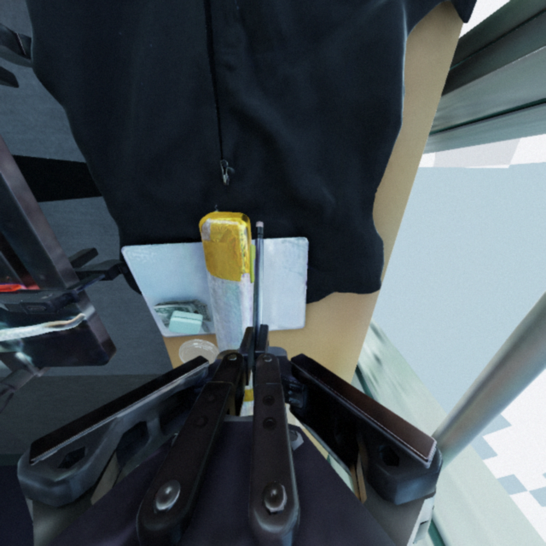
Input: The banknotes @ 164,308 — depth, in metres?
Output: 0.332 metres
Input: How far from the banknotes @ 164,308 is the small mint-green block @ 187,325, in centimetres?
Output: 5.1 centimetres
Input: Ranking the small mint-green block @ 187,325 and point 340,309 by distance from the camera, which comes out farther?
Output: point 340,309
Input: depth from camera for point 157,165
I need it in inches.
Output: 9.8 inches
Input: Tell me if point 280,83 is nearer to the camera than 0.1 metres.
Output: no
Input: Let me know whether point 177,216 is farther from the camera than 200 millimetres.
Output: yes
